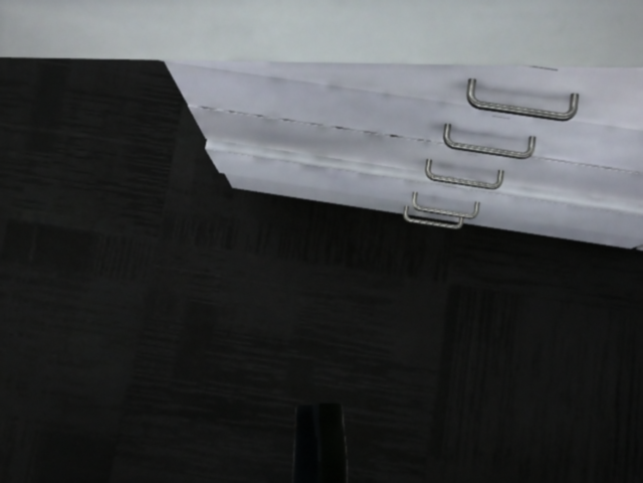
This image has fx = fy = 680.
| distant one of the counter drawer at 567,179, the point at 494,245 | the point at 494,245 |
| the point at 324,311 camera range | 1.4 m |
| depth of the point at 214,219 | 1.4 m |
| the point at 34,141 distance from viewpoint | 1.4 m |
| depth to the point at 43,208 | 1.4 m |
| range to the point at 270,416 | 1.3 m |
| camera-to-point at 28,275 distance | 1.4 m |
| the counter drawer at 567,179 ↔ the point at 270,416 distance | 0.7 m |
